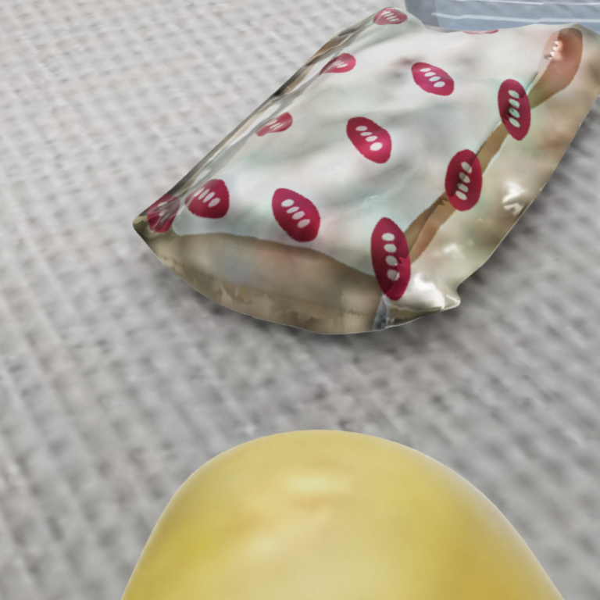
Looking at point column 235, row 141 and point column 275, row 206, what sits nearer the lens is point column 275, row 206.
From the viewpoint of this photo, point column 358, row 213 is 12.0 inches away.
The estimated distance from point column 172, row 237 to point column 436, row 206 is 2.8 inches.
The distance between the camera and point column 208, row 282 comes out to 12.7 inches.
Measured from the camera, point column 323, row 233 is 11.8 inches away.
The actual distance between point column 323, row 233 and point column 358, row 213 is close to 0.4 inches.
Point column 436, row 206 has a depth from the camera of 12.5 inches.
